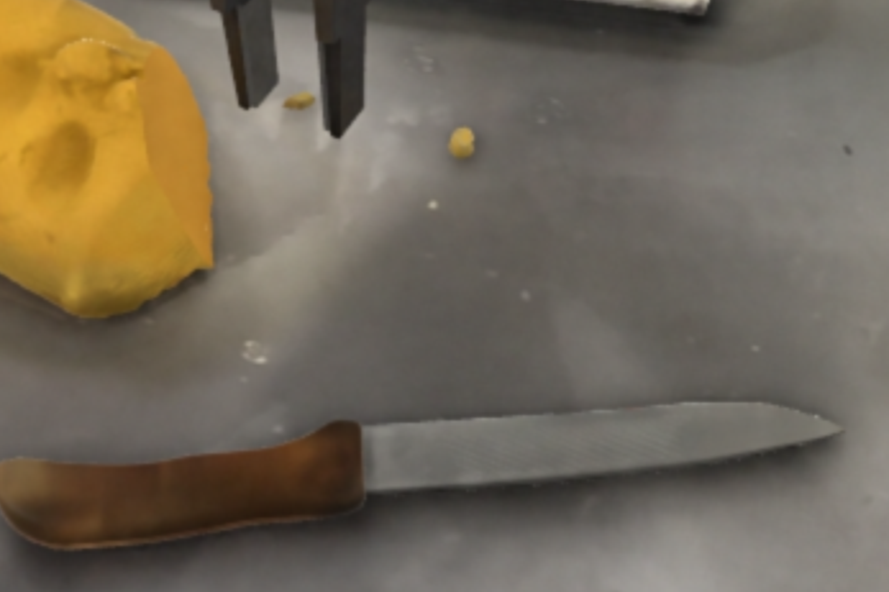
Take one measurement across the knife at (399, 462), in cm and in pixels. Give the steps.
True span ≈ 29.7 cm
Edge pixels: (0, 510), (806, 414)
Span in pixels = √((806 - 0)² + (510 - 414)²) = 812 px
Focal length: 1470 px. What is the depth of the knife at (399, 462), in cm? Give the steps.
Distance from the camera = focal length · true span / span in pixels = 1470 · 29.7 / 812 = 53.8 cm
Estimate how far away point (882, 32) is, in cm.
72.7
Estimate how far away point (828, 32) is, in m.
0.726
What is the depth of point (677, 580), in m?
0.520
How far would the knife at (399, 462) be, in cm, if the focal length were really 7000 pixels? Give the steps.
Distance from the camera = focal length · true span / span in pixels = 7000 · 29.7 / 812 = 256.0 cm
